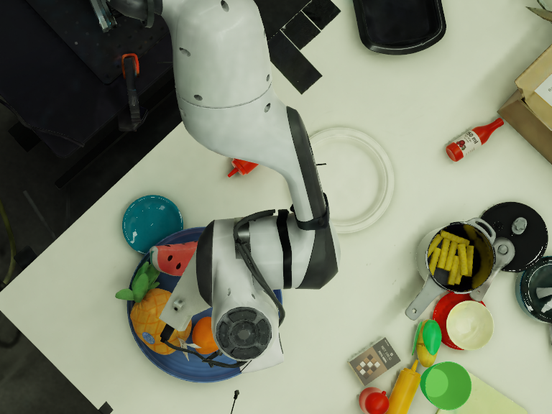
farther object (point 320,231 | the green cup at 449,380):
The green cup at 449,380.
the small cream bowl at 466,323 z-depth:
1.7m.
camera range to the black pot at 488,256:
1.7m.
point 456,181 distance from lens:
1.7m.
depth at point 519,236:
1.7m.
